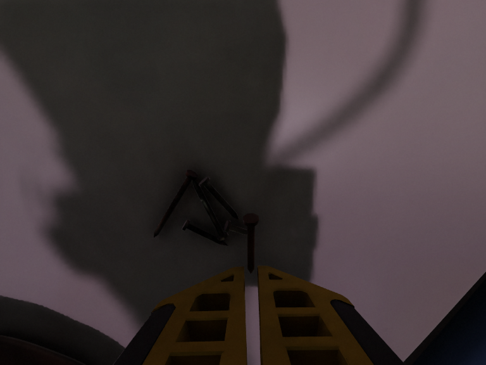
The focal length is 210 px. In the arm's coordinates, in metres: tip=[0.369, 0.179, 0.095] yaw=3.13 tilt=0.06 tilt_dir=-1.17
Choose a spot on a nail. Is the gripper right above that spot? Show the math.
Nail: pixel (224, 204)
Where the gripper would land: (250, 238)
Gap right in the image ≈ -0.012 m
Gap up in the image ≈ 0.023 m
Image right, in the arm's axes = (cos(yaw), sin(yaw)) = (cos(3.13), sin(3.13)) = (-1.000, 0.012)
Image up, in the arm's axes = (-sin(yaw), cos(yaw)) = (-0.012, -1.000)
Move = gap right · image right + gap up · image up = -0.012 · (-1.000, 0.012) + 0.023 · (-0.012, -1.000) = (0.012, -0.023) m
New position = tip + move = (0.369, 0.179) + (0.012, -0.023) = (0.381, 0.156) m
Distance to move = √(0.012² + (-0.023)²) = 0.026 m
Lined up (within 0.02 m)? 0.026 ≥ 0.02, so no
